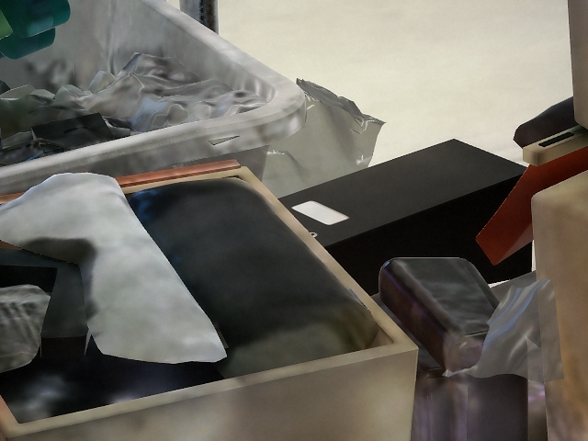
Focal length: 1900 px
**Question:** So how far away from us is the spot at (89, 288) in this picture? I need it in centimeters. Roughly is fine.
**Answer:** 59

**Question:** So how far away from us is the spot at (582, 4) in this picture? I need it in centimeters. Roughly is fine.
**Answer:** 61

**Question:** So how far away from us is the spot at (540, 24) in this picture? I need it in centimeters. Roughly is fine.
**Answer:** 202

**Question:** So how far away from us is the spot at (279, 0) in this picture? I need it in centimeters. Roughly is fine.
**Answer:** 211

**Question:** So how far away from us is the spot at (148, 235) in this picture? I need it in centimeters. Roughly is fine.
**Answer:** 63

